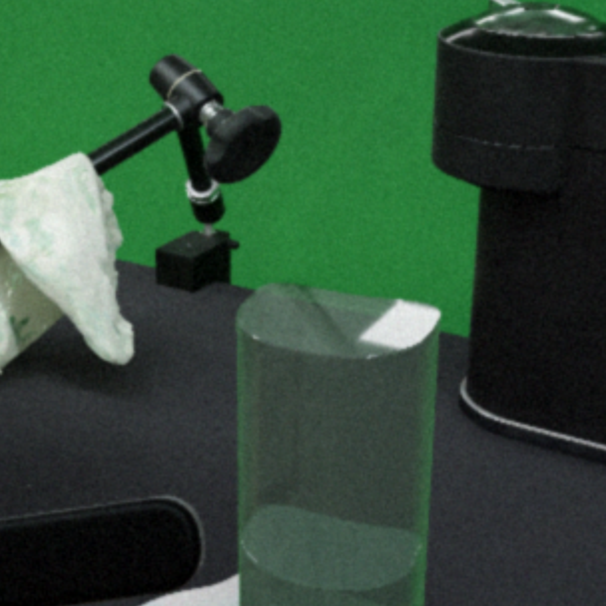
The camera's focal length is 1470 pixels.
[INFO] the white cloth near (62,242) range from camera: 1117 mm
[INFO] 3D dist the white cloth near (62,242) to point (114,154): 94 mm
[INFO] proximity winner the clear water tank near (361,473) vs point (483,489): the clear water tank near (361,473)
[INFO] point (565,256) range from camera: 1056 mm
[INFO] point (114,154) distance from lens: 1167 mm
